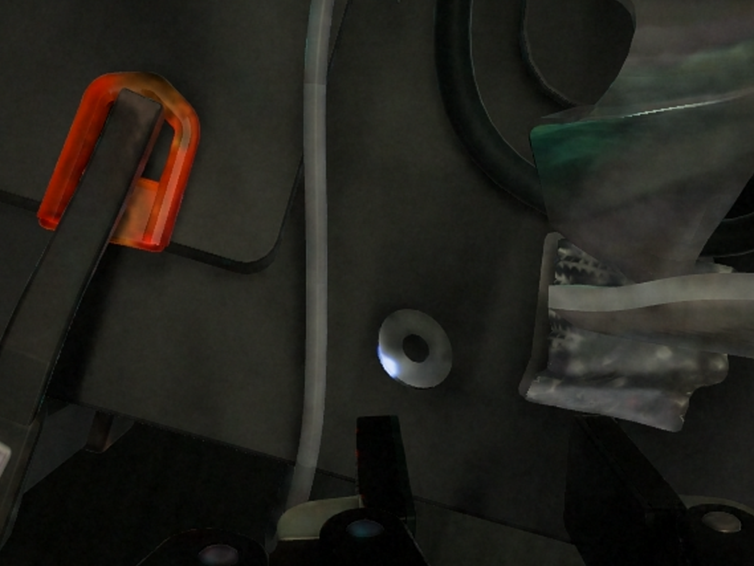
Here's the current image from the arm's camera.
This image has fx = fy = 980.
left or right of the jaws: the surface at (17, 289) -> left
Needed: the hand-frame displacement taking the fingertips to the washer. Use centimetres. Number only. Positive means right and down and forward. -> [0, 0, 7]
Q: lateral offset of the surface at (170, 52) from the end effector's fingertips. Use centimetres. Number only. Positive means right. -> -6
Relative to the gripper, how far over to the left or right is the surface at (264, 199)? Use centimetres. Number only. Positive means right. -> -4
